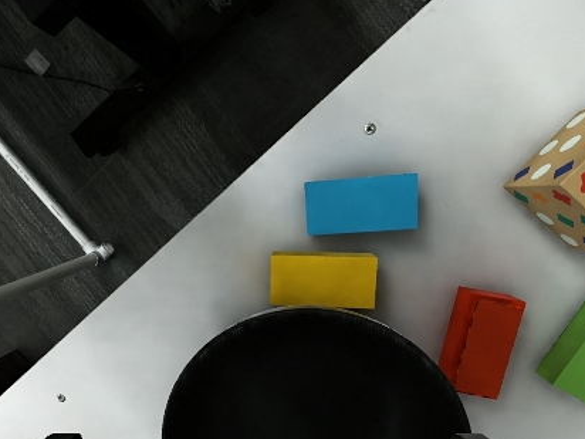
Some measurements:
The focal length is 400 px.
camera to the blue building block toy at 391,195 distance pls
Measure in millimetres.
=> About 249 millimetres from the camera.
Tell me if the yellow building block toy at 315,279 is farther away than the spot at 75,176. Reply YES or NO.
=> NO
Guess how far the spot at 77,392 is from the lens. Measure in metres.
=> It's roughly 0.283 metres from the lens.
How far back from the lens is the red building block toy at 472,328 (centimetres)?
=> Depth: 25.3 centimetres.
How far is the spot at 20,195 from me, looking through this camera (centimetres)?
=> Its depth is about 112.0 centimetres.
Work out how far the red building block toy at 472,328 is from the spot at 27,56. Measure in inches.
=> roughly 51.2 inches
